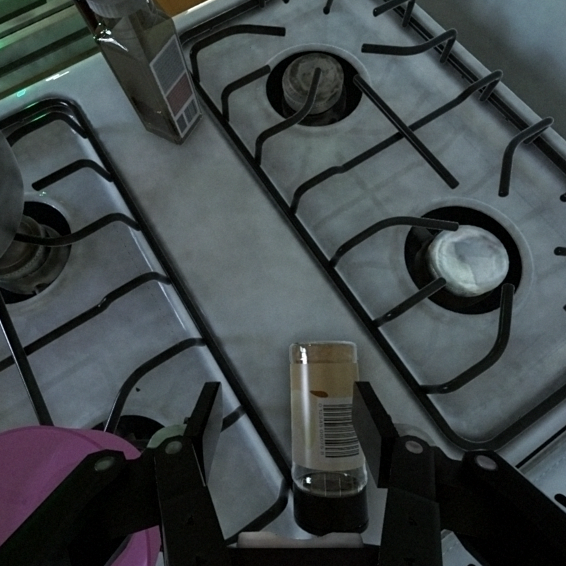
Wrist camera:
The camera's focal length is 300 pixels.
**Question:** For this image, is the camera closer to the square glass jar near (148, 82) or not, when compared with the spot at pixel (398, 42)? Yes or no?
**Answer:** Yes.

**Question:** Where along the depth axis is the spice container near (326, 371), counting from the camera? Answer in a sentence.
**Answer:** The distance from the camera to the spice container near (326, 371) is 0.182m.

**Question:** Is it the spot at pixel (13, 194) or the spot at pixel (159, 169) that's farther from the camera? Answer in a sentence.
**Answer:** Checking the spot at pixel (13, 194) against the spot at pixel (159, 169), the farther from the camera turns out to be the spot at pixel (159, 169).

